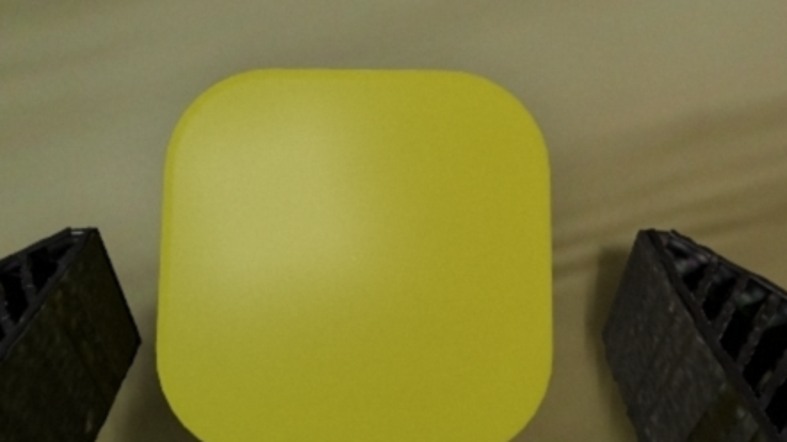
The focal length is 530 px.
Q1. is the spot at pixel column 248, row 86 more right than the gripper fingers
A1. No

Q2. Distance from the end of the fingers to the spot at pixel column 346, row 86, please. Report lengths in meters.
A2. It measures 0.028 meters.

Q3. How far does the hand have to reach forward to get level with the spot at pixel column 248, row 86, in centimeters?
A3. Estimated 0.5 centimeters.

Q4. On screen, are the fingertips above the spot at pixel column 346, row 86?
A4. No.

